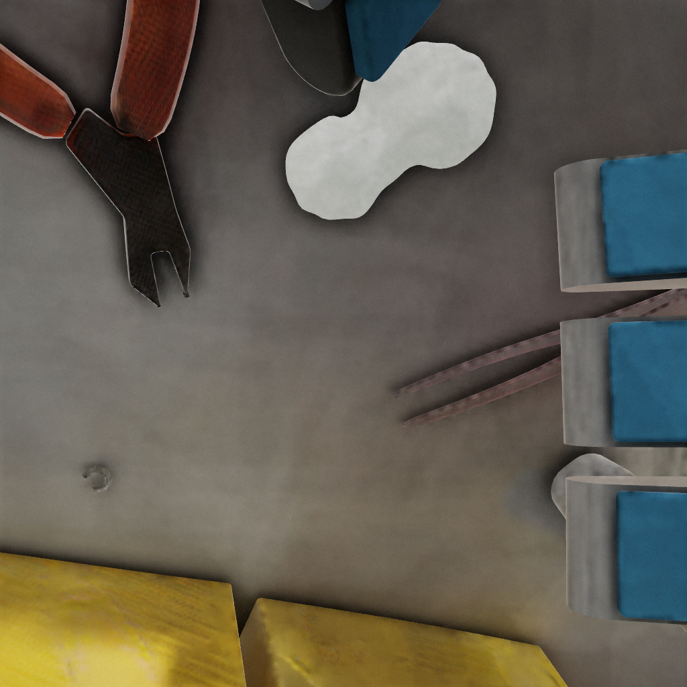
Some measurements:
Seen from the camera, the point at (105,433) lies at a depth of 16.6 centimetres.
The extra depth of the pink tweezers located at (526,381) over the orange pliers located at (107,149) is 5.0 centimetres.
The white two-lobed blob located at (429,117) appears at a camera distance of 13.5 centimetres.
